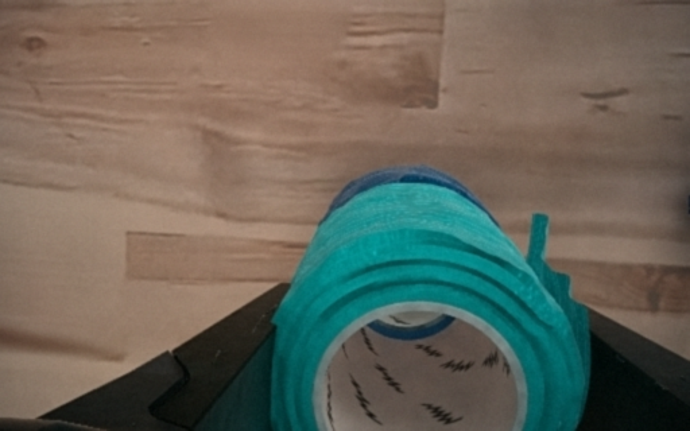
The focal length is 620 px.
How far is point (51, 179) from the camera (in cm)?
20.1
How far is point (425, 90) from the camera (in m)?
0.191
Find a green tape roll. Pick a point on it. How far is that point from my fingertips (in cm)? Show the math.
Where the fingertips would meet: at (422, 322), depth ≈ 11.0 cm
Green tape roll: at (483, 380), depth ≈ 10.3 cm
Ahead = object depth − fingertip depth = 10.3 − 11.0 = -0.7 cm
Right of the fingertips ≈ 0.9 cm
Down from the fingertips ≈ 0.8 cm
Distance = √(ahead² + right² + down²) = √((-0.7)² + 0.9² + 0.8²) = 1.4 cm
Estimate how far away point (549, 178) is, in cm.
19.2
